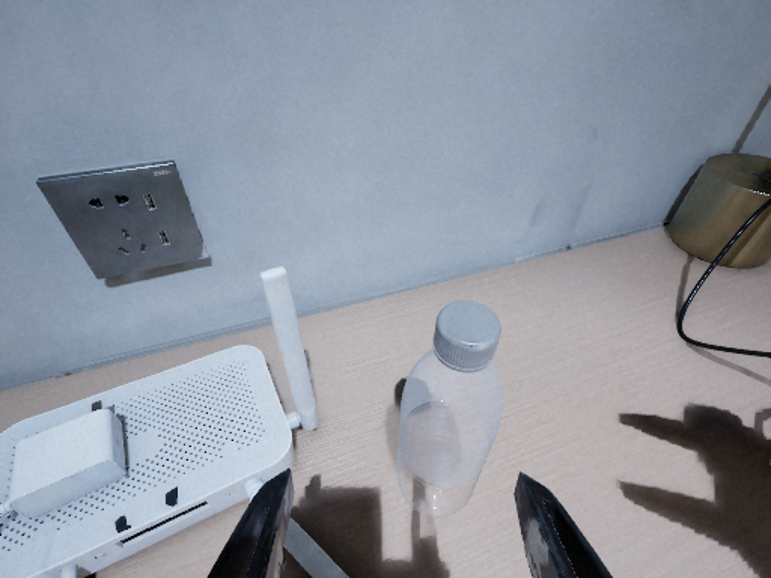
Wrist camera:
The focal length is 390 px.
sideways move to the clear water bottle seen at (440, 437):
right by 2.3cm
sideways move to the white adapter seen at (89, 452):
left by 19.5cm
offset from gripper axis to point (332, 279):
left by 6.3cm, down by 6.6cm
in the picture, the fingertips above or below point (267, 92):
below
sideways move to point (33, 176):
left by 24.6cm
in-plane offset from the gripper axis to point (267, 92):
left by 9.1cm, up by 11.0cm
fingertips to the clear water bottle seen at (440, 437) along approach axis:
7.3cm
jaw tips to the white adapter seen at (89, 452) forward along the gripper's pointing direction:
10.7cm
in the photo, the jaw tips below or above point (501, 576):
above
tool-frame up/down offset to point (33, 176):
up by 5.7cm
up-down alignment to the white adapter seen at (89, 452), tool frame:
down by 10.1cm
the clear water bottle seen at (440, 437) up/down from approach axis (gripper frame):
down by 5.5cm
